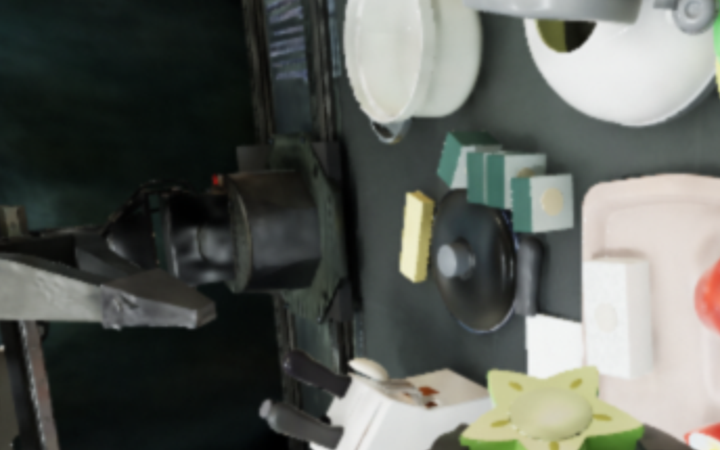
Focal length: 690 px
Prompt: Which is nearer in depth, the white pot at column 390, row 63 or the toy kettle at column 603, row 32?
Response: The toy kettle

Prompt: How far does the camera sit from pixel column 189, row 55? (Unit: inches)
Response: 37 in

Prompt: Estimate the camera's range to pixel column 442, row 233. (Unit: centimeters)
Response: 58 cm

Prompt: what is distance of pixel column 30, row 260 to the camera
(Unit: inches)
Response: 10 in

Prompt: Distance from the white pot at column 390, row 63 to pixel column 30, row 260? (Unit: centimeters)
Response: 41 cm

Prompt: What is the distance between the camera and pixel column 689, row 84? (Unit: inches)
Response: 13 in

